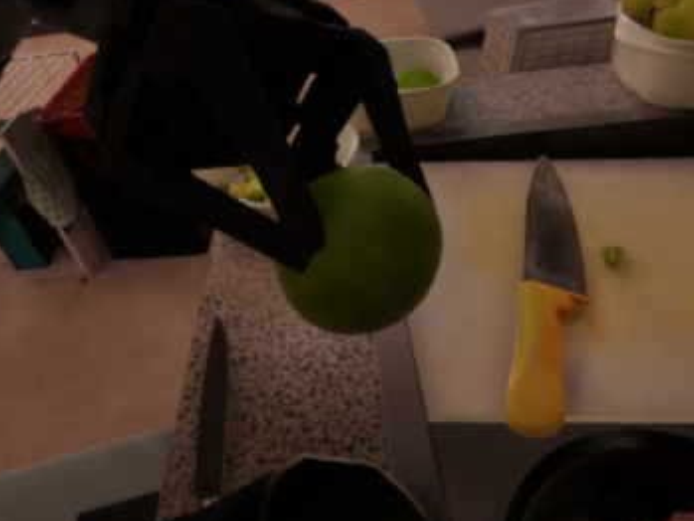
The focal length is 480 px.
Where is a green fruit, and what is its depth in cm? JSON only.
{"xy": [376, 269], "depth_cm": 12.7}
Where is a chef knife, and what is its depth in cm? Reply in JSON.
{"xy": [539, 370], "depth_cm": 27.9}
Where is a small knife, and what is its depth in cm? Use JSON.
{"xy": [215, 372], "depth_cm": 30.2}
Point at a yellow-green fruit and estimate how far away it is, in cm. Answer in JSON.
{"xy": [679, 14], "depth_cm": 41.4}
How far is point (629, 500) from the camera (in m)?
0.370
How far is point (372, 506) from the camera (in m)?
0.179
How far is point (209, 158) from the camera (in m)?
0.195
